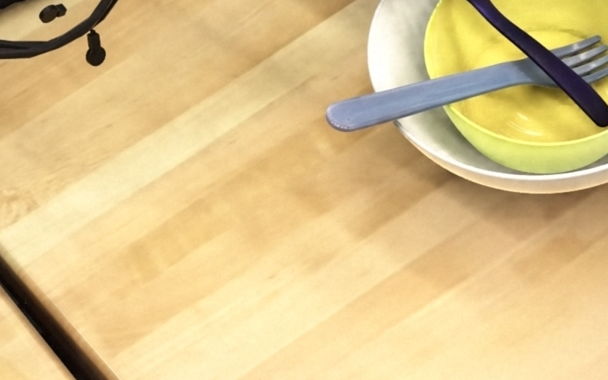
- Please report the distance between the lens and the blue-grey fork at 511,72. I need it in cm. Roughly is fine. Don't use digits.
- one hundred twenty-nine centimetres
- How far off is the spot at pixel 170,362 from whoever took this picture in cm? Roughly is fine. Don't use digits.
- one hundred twenty-nine centimetres
- distance camera the spot at pixel 210,283
I need it in cm. Roughly is fine. Don't use digits.
- one hundred thirty-two centimetres
- What's the range from the camera to the spot at pixel 430,109 in cm? Roughly is fine. Don't use digits.
- one hundred twenty-six centimetres
